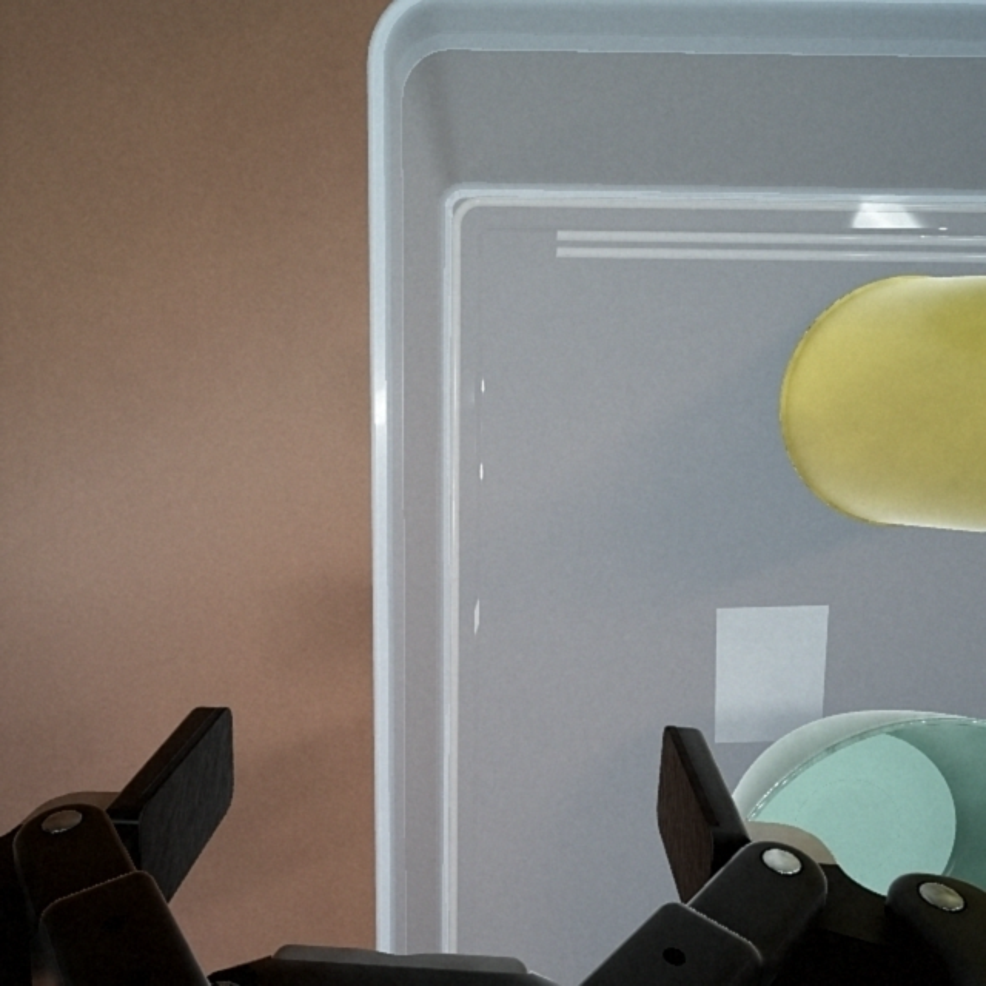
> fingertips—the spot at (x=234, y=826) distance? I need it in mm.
The fingertips are 138 millimeters from the spot at (x=234, y=826).
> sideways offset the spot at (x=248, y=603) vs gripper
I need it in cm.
From here, 7 centimeters left.
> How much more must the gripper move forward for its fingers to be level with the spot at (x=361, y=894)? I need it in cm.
8 centimeters ahead.
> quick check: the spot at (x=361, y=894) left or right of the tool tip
Left.
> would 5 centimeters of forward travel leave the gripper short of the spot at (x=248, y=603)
Yes
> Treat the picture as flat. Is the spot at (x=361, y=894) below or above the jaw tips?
In the picture, the spot at (x=361, y=894) is below the jaw tips.
